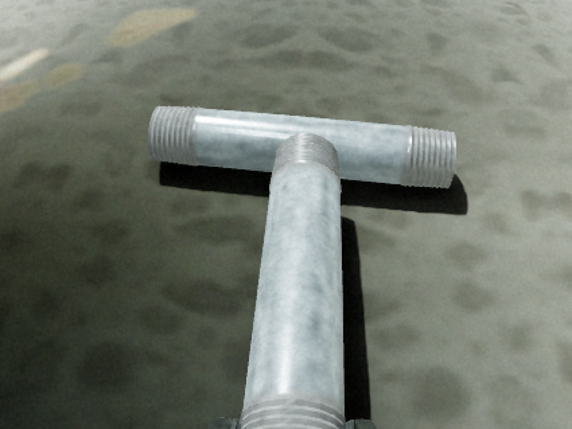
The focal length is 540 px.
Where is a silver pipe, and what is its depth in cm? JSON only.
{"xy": [380, 153], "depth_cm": 16.5}
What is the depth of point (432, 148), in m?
0.163
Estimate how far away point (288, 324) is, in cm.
10.1
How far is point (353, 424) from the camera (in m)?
0.089
